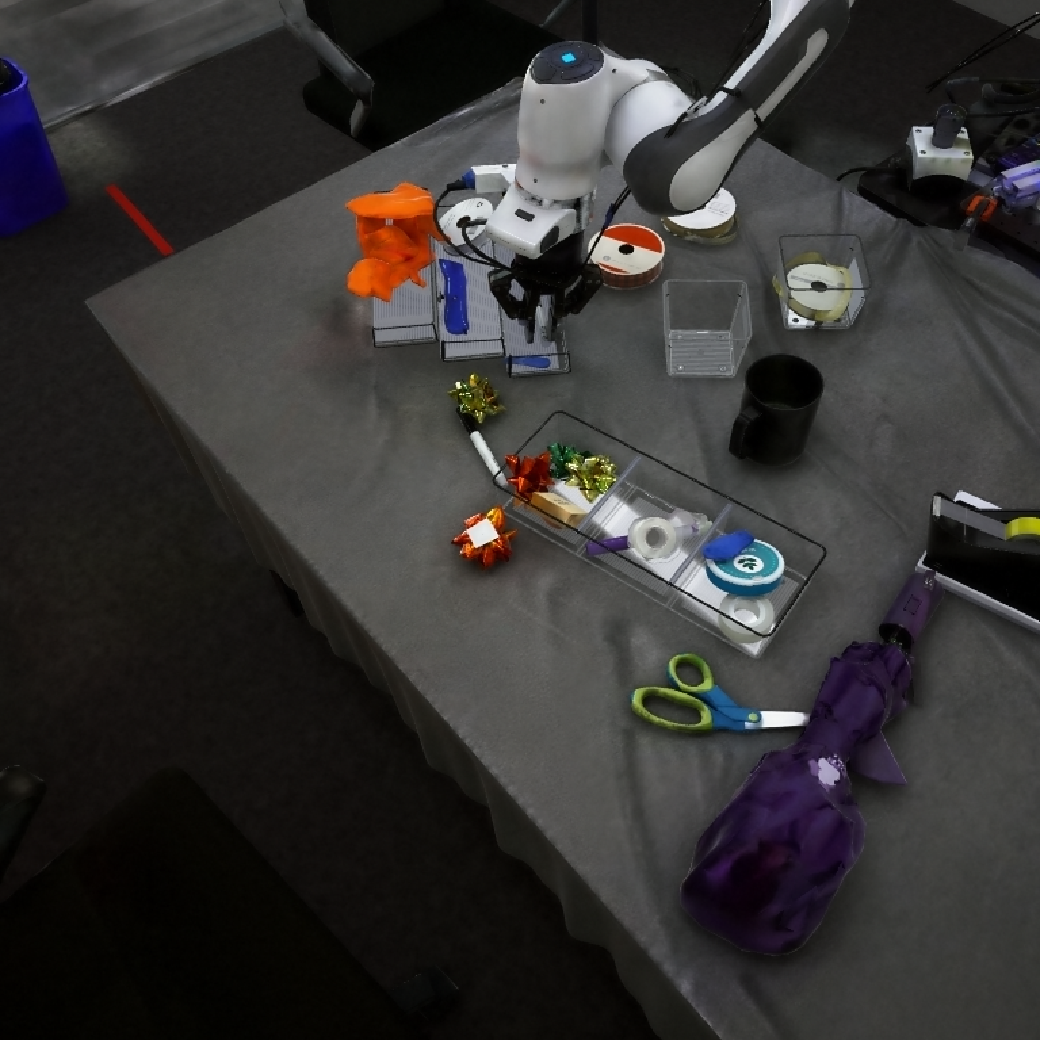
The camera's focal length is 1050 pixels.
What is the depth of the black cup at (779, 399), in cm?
114.2
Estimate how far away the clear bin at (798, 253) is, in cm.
129.3
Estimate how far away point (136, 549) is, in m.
2.04
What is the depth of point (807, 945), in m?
0.89
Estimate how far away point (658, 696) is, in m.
1.03
